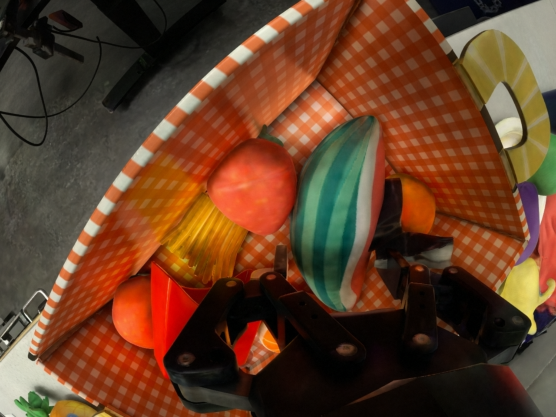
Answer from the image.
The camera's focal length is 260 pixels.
Q: Find the depth of the red stuffed toy seen at [242, 178]. Roughly is fine. Say it as you would aloud.
A: twelve centimetres
Q: Depth of the stuffed watermelon slice seen at [345, 154] from the viewer? Roughly is fine. Say it as you would aloud.
A: twelve centimetres
Q: Along the viewing direction, how far away is the spot at pixel [258, 182]? Roughly is fine. Say it as you would aloud.
A: twelve centimetres
Q: Is the spot at pixel [197, 162] nearer to the camera than the spot at pixel [258, 79], or the other way round?
A: the spot at pixel [258, 79]
Q: Can you estimate how far the stuffed watermelon slice seen at [345, 154] is from the red stuffed toy seen at [242, 178]? Roughly is fine. Say it as you would aloud.
A: five centimetres
Q: Can you tell how far the spot at pixel [229, 317] is from the camera? Roughly is fine. Say it as you would aloud.
A: eleven centimetres
Q: what is distance of the spot at pixel [250, 78] to the camera
Roughly is fine. Say it as you would aloud.
A: eight centimetres
